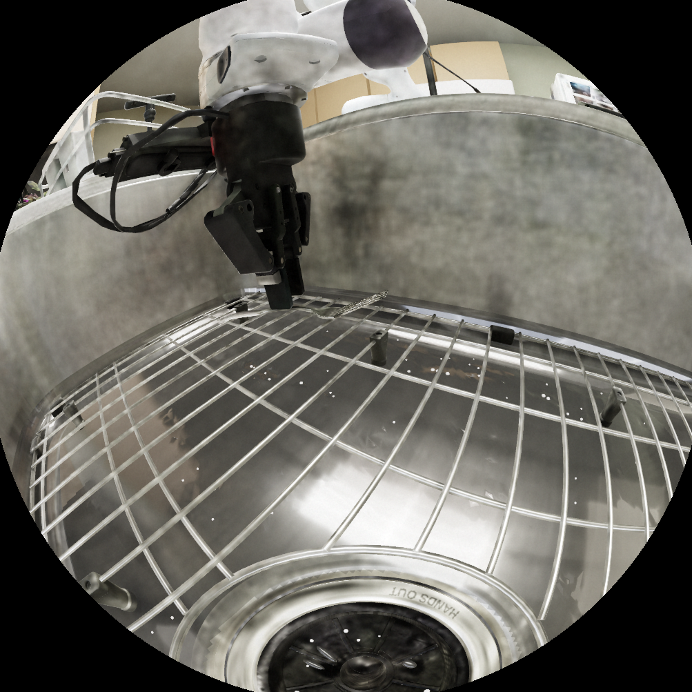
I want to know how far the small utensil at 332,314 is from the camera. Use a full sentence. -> Seen from the camera, the small utensil at 332,314 lies at a depth of 21.3 centimetres.
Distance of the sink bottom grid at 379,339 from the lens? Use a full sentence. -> The estimated depth of the sink bottom grid at 379,339 from the camera is 17.9 centimetres.
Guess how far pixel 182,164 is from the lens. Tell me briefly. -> Pixel 182,164 is at a depth of 15.0 centimetres.
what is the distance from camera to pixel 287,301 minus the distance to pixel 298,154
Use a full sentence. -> The depth gap between pixel 298,154 and the farther pixel 287,301 is 6.4 centimetres.
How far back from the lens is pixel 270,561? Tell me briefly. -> Pixel 270,561 has a depth from the camera of 6.0 centimetres.
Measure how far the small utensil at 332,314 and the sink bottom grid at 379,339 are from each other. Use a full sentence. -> Measured in 3D, the distance from the small utensil at 332,314 to the sink bottom grid at 379,339 is 5.3 centimetres.
